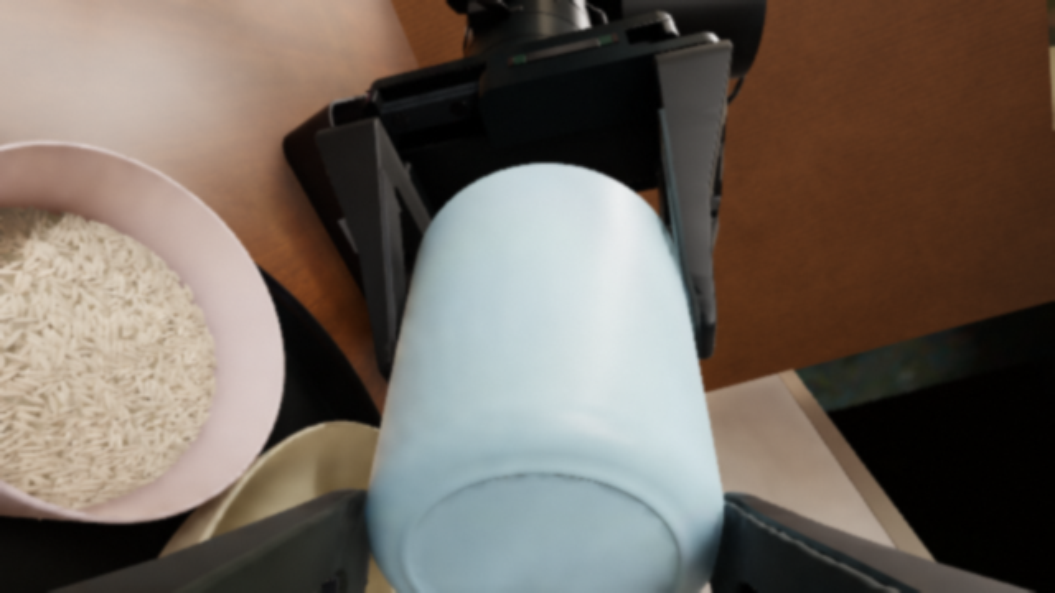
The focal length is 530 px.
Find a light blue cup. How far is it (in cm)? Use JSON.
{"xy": [569, 382], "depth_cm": 7.4}
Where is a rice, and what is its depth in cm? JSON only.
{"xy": [68, 315], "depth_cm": 17.1}
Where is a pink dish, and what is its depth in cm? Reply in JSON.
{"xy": [89, 173], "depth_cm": 17.7}
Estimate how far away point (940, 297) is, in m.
0.81
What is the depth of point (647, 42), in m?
0.16
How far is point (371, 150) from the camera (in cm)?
15.4
